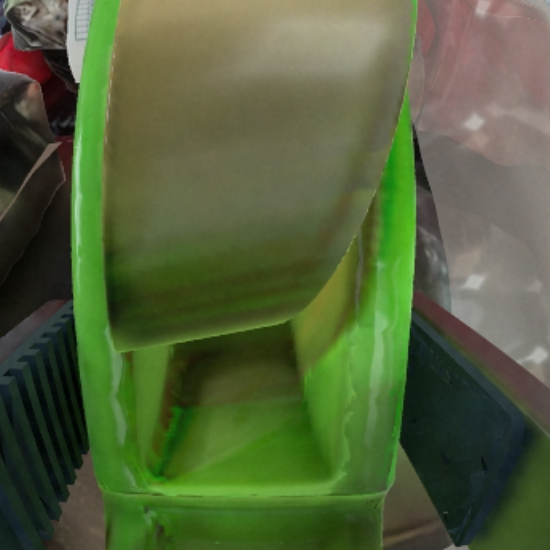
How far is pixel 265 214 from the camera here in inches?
1.31

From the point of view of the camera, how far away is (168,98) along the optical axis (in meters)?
0.028

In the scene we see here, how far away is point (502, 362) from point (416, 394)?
17 millimetres

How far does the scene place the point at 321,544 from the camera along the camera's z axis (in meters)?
0.058

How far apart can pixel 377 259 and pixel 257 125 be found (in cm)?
3.2

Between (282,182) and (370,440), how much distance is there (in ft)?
0.133

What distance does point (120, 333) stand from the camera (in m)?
0.044

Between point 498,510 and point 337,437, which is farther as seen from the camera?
point 337,437

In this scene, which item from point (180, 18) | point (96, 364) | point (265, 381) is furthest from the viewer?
point (265, 381)

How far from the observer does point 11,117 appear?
0.158 m

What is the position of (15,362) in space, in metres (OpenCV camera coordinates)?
(-0.034, 0.011, 0.044)

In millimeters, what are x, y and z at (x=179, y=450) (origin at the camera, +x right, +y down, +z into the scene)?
(-17, 31, 65)

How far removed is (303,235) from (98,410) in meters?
0.040

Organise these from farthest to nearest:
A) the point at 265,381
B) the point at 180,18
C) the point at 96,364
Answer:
1. the point at 265,381
2. the point at 96,364
3. the point at 180,18

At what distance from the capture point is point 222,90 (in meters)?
0.028

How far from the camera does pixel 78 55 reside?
6.81 inches

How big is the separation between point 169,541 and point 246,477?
19 millimetres

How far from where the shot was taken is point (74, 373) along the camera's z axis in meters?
0.060

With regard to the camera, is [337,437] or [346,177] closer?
[346,177]

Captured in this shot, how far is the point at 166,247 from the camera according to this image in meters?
0.034

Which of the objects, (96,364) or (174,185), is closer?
(174,185)

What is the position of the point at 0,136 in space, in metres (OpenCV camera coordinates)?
(-0.130, -0.070, 0.154)

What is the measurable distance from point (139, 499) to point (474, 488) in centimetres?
5.0
